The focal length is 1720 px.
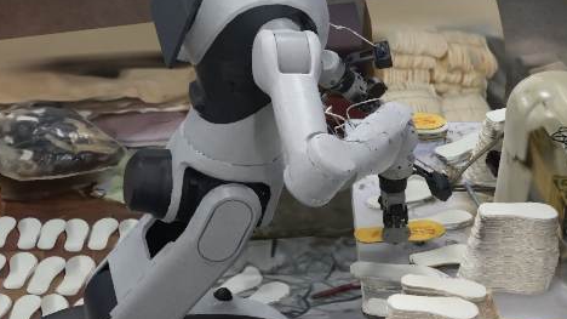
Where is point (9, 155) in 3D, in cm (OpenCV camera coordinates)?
(-81.0, -1.1, 509.6)

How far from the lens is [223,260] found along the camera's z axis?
3730 millimetres

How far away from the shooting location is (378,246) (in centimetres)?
359.3

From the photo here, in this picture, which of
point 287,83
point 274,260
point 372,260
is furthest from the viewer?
point 274,260

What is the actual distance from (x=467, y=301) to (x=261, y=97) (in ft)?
2.25

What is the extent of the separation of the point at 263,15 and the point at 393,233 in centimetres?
52.1

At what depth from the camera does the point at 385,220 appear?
3.50 m

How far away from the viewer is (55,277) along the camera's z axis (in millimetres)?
4900

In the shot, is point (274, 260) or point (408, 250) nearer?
point (408, 250)

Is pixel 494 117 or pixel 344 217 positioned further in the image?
pixel 344 217

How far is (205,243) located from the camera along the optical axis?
369.8 cm

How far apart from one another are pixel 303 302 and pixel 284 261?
0.16 m

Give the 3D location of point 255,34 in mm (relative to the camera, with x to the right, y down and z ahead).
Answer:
(-56, -247, 3408)

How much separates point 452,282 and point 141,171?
2.676ft

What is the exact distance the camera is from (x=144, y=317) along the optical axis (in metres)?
3.77

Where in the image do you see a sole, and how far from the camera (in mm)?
[70, 283], 4866 mm

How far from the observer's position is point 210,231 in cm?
368.5

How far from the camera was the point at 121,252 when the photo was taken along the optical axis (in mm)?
3881
